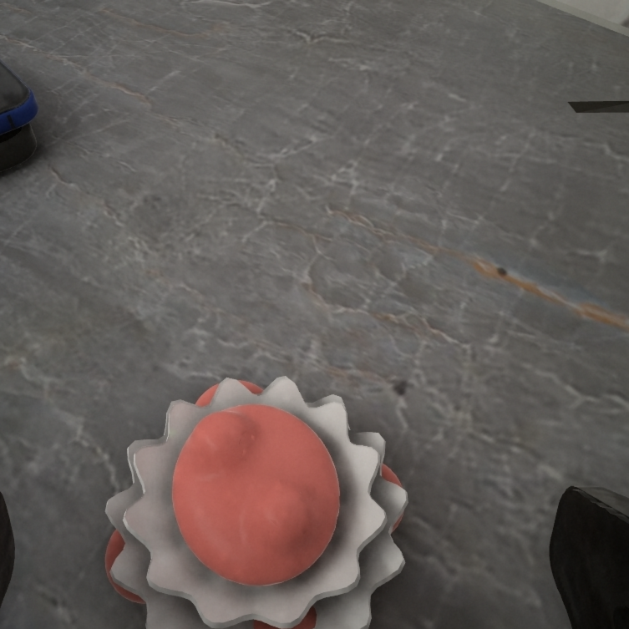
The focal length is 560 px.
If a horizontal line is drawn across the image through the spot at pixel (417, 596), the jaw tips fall above it.
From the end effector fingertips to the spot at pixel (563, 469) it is 7.9 cm.
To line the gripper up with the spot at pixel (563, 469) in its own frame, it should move 6.9 cm to the right and 1.7 cm down.
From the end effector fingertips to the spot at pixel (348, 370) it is 6.4 cm.
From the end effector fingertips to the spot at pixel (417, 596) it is 4.4 cm.
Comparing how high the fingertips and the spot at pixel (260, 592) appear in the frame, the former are higher.
